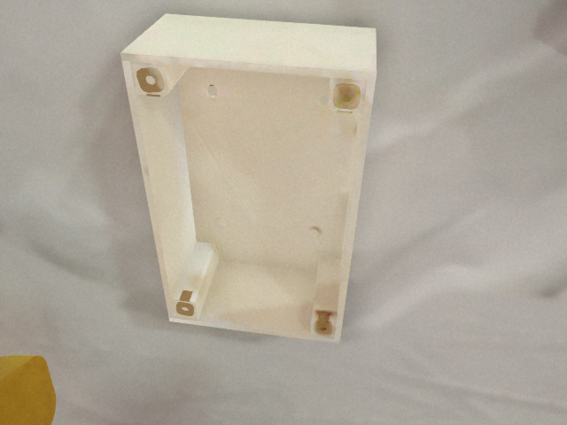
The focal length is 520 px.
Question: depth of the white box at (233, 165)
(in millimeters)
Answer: about 198 mm

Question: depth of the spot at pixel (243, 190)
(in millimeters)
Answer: about 204 mm

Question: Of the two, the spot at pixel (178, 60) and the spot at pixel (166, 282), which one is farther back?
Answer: the spot at pixel (166, 282)

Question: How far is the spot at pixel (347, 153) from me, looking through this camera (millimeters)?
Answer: about 187 mm

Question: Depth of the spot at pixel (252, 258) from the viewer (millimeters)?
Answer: about 227 mm

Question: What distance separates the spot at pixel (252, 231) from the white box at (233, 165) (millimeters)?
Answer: about 33 mm

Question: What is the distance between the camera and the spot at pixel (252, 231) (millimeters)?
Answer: about 217 mm

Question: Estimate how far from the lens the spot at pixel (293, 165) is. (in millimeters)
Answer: about 193 mm

